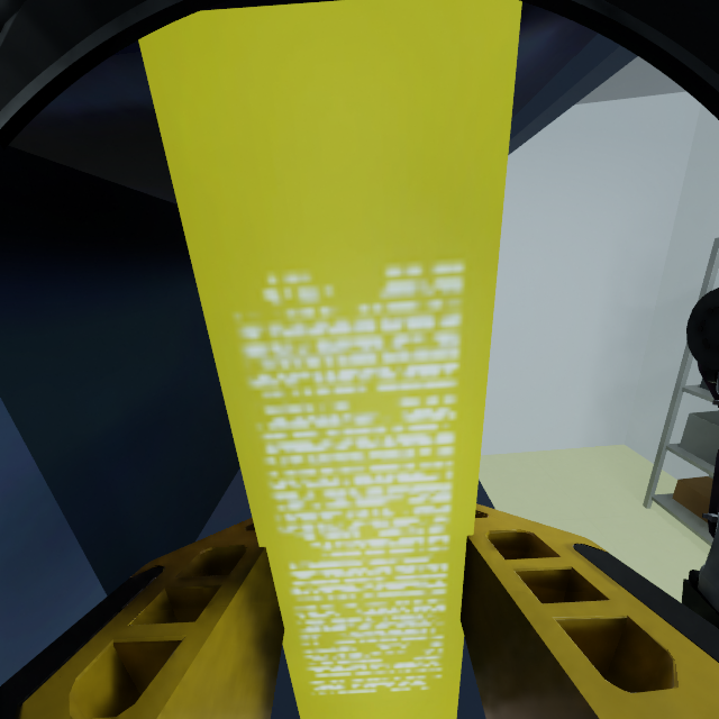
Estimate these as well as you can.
The z-distance from the camera to pixel (383,278) is 47 millimeters.
In this photo, of pixel (389,103) and pixel (717,349), the one closer to the camera is pixel (389,103).
The nearer to the camera, of pixel (576,682) and pixel (262,433), is pixel (576,682).
Straight-line distance, pixel (389,103) to pixel (220,167): 26 millimeters.
From where the picture was taken, pixel (220,167) is about 41 millimeters away.
The camera sees pixel (226,569) at a depth of 69 millimeters.
